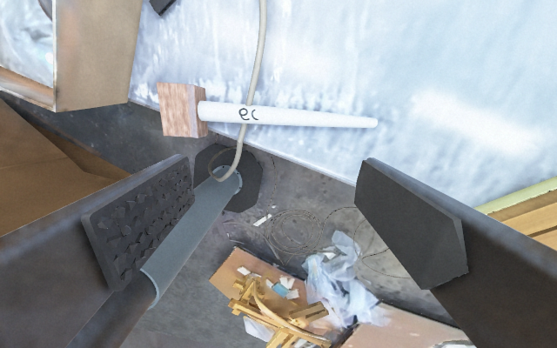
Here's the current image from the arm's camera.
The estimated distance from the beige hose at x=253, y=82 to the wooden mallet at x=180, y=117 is 142mm.
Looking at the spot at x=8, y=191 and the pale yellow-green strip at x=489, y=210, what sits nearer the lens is the pale yellow-green strip at x=489, y=210.
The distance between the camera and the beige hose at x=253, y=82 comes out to 306mm.
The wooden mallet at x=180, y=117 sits 318mm from the camera.
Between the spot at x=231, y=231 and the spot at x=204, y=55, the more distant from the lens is the spot at x=231, y=231.
